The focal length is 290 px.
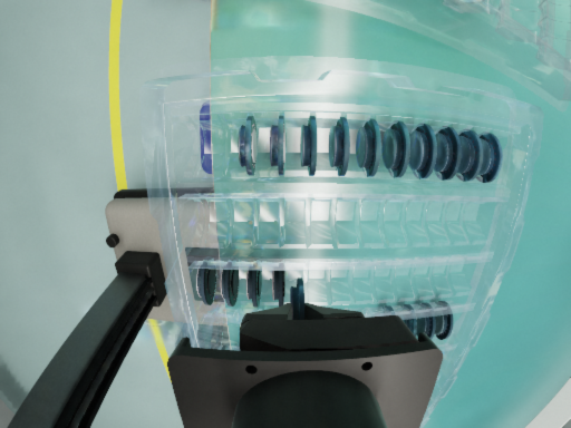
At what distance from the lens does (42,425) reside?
279 millimetres

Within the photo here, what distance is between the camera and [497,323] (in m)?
0.283

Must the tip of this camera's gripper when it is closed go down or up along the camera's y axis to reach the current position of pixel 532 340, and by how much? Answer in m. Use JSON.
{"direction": "down", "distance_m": 0.131}

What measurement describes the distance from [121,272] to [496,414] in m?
1.052

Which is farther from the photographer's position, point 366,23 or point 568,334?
point 568,334

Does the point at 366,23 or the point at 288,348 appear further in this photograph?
the point at 366,23

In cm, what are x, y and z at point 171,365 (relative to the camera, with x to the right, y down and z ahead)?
(-4.1, 5.4, 8.8)

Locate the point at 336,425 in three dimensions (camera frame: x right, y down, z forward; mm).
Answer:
(14, 57, 63)

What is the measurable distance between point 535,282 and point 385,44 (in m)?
0.332

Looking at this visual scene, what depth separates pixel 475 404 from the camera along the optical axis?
36.4cm

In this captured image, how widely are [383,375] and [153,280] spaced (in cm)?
82.6

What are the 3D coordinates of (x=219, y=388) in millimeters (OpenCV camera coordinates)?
(-24, 63, 90)

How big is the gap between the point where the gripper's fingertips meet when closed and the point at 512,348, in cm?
37.6

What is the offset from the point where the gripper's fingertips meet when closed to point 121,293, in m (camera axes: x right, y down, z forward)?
(-0.450, 0.146, 0.477)

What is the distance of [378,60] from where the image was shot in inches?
7.20

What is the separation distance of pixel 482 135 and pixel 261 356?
218 mm

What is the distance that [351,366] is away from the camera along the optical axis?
0.088m

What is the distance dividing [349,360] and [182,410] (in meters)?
0.069

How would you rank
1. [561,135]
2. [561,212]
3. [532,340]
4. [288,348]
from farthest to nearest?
[532,340]
[561,212]
[561,135]
[288,348]

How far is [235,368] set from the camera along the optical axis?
0.088 m

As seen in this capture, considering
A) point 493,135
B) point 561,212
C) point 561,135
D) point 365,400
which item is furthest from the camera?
point 561,212

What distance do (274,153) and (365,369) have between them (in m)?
0.131

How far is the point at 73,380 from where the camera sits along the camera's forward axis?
0.391m

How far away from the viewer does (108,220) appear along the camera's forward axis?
79.9cm

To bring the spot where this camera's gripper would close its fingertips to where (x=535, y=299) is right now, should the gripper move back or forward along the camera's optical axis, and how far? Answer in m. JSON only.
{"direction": "forward", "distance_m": 0.078}

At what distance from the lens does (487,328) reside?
0.934ft

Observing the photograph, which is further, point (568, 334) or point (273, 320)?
point (568, 334)
